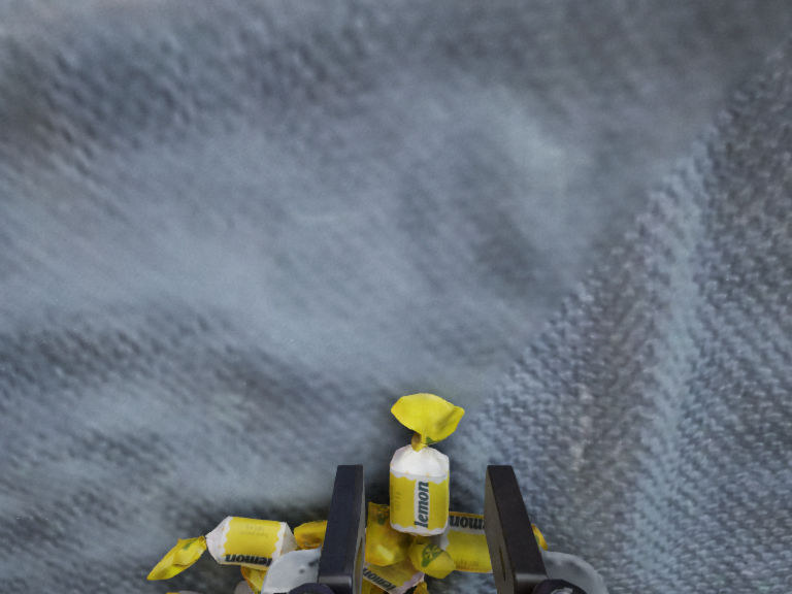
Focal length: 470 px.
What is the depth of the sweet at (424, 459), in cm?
13.3
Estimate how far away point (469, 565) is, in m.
0.133
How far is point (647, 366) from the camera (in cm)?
12.4
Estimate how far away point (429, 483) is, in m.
0.124
